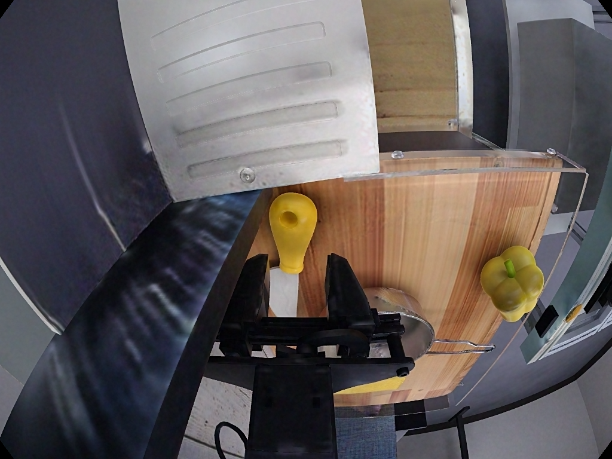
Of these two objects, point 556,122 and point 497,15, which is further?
point 497,15

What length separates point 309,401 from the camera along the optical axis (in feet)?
0.238

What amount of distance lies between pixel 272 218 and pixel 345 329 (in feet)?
0.236

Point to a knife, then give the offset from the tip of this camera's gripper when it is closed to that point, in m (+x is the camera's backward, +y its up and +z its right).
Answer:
(294, 233), offset (0.006, 0.019, -0.001)

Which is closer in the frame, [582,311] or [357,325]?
[357,325]

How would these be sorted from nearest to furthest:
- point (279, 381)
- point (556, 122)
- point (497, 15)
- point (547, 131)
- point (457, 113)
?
point (279, 381), point (457, 113), point (556, 122), point (547, 131), point (497, 15)

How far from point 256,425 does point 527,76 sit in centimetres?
61.1

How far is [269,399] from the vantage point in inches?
2.86

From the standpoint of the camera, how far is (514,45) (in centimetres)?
28.5

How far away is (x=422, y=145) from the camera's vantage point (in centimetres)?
15.7

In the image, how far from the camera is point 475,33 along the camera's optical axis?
416mm

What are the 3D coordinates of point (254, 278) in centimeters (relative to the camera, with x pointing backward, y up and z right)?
(-12.1, -2.4, -2.5)

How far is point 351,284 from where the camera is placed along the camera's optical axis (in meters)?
0.117

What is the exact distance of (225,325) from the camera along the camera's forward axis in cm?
9.6

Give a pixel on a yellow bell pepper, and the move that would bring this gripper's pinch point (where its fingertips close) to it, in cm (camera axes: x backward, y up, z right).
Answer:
(514, 271), offset (1.1, -0.8, 14.7)

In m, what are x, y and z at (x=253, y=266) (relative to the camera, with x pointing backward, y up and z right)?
(-0.129, -0.019, -0.027)

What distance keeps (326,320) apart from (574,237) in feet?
2.799

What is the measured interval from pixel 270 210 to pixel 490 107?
72.9cm

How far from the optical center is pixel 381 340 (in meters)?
0.107
